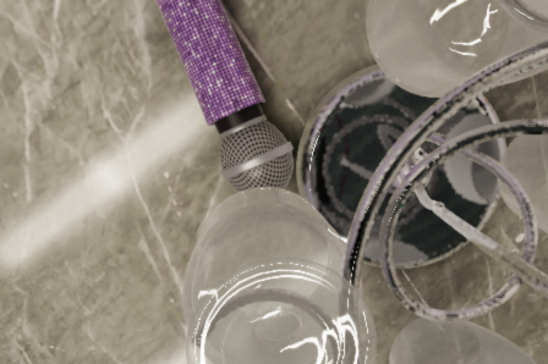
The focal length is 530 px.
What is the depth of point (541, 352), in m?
0.414
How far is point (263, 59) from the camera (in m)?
0.365
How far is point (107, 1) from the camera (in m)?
0.357
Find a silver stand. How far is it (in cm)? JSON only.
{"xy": [385, 170], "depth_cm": 14.4}
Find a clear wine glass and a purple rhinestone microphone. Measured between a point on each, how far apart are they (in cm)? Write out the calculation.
Clear wine glass: at (290, 347), depth ≈ 15.4 cm
Purple rhinestone microphone: at (229, 110), depth ≈ 33.0 cm
Difference in the image plane ≈ 11.4 cm
Depth difference = 33.0 − 15.4 = 17.6 cm
Total distance = √(difference in the image plane² + depth difference²) = √(11.4² + 17.6²) = 21.0 cm
